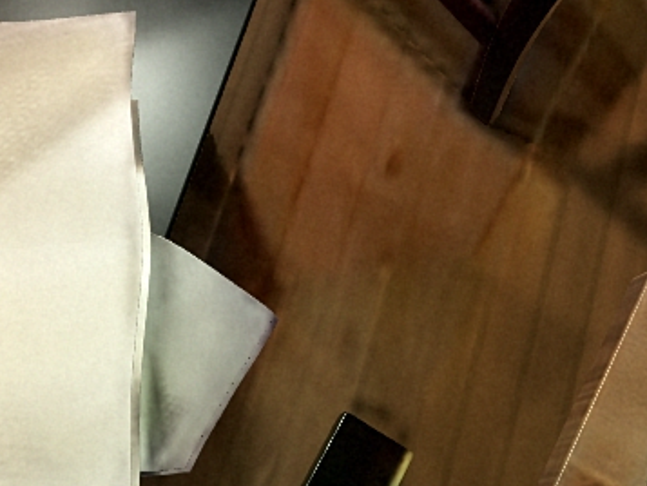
- For this image, determine the depth of the white napkin near x=40, y=321. A rough figure will do. Reply in plain English.
- About 34 cm from the camera.
- Need the farther of point x=240, y=448 and point x=232, y=307 from the camera. Reply in plain English.
- Point x=240, y=448 lies farther out.
- Distance from camera: which is greater, point x=374, y=209 or point x=156, y=93? Reply in plain English.
- Point x=374, y=209 sits farther back.
- does point x=482, y=407 exceed 300 cm in distance from the camera
- No.
- the depth at point x=194, y=211? A rough figure will do. Reply in plain English.
- Depth: 122 cm.
- Depth of point x=176, y=262 from the viewer? A rough figure will do. Reply in plain English.
- It's about 36 cm away.
- Tell me the distance between the white napkin near x=40, y=321 and point x=240, y=448. A rough figure will do. Reply in plain English.
- About 84 cm, straight-line.
